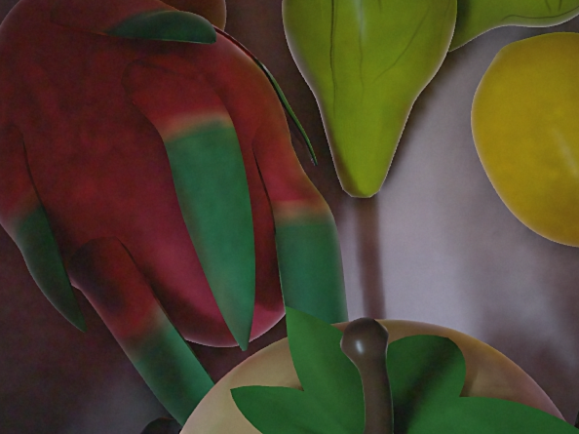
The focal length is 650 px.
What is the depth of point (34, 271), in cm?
17.8
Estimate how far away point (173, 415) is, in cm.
19.0
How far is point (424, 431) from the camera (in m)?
0.068
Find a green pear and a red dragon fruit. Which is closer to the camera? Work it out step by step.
Green pear: at (356, 27), depth ≈ 21.2 cm
Red dragon fruit: at (196, 159), depth ≈ 17.2 cm
Depths: 17.2 < 21.2
Closer: red dragon fruit
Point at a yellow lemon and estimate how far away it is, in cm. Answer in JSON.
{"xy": [535, 134], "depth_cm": 19.9}
